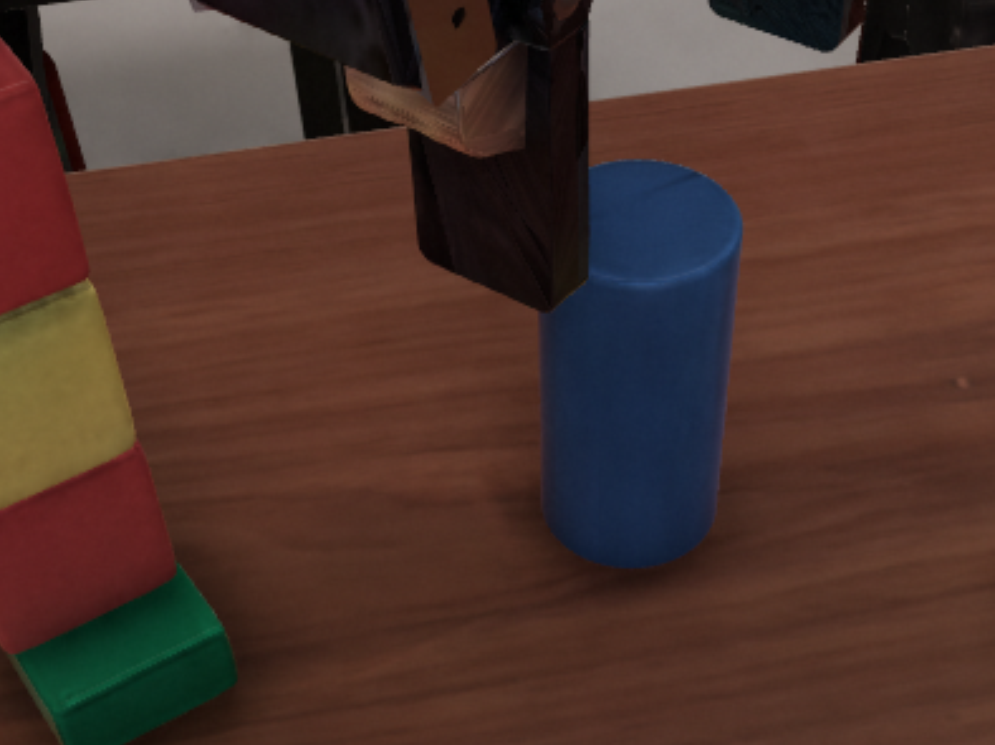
What's the physical length of the long green block seen at (89, 695)? Roughly is fine.
3 centimetres.

Camera-wise, the yellow rectangular block seen at (44, 420) or the blue cylinder block seen at (597, 486), which is closer?
The yellow rectangular block.

Find the true width of the long green block seen at (89, 695). Roughly is fine.
2 centimetres.

Straight-line distance, the yellow rectangular block seen at (44, 420) to the blue cylinder block seen at (597, 486)? Roughly is fine.
9 centimetres.

